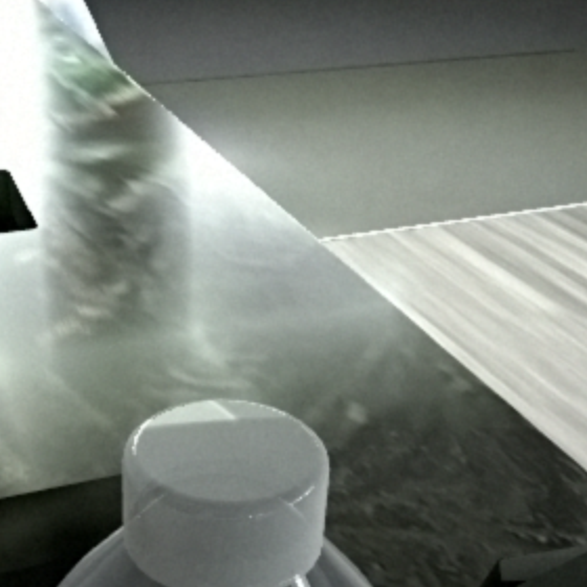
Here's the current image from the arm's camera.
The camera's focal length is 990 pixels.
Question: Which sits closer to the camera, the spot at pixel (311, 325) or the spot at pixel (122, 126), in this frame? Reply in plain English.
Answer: That would be the spot at pixel (311, 325).

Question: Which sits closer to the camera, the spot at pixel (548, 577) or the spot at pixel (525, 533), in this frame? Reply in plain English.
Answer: That would be the spot at pixel (548, 577).

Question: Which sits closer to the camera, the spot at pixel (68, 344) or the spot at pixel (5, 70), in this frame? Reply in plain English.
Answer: That would be the spot at pixel (68, 344).

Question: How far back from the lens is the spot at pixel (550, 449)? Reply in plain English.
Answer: About 466mm from the camera.

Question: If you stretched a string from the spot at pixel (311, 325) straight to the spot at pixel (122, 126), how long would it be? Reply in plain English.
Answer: The distance is about 430mm.

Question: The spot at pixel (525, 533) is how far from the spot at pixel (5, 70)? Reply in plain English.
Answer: About 899mm.

